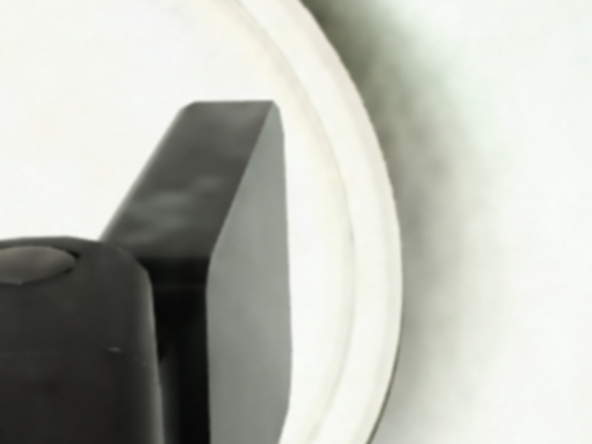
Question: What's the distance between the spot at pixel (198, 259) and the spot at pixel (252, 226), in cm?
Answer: 1.8 cm

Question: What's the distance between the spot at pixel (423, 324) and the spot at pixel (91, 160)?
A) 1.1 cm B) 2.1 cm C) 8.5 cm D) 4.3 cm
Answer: C

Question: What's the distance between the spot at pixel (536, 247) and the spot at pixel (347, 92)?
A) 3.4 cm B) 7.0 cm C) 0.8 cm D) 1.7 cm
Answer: B

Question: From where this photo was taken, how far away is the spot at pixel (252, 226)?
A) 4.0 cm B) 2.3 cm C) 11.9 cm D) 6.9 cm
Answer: C

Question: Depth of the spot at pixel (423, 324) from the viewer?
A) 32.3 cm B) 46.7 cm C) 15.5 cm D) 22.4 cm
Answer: B

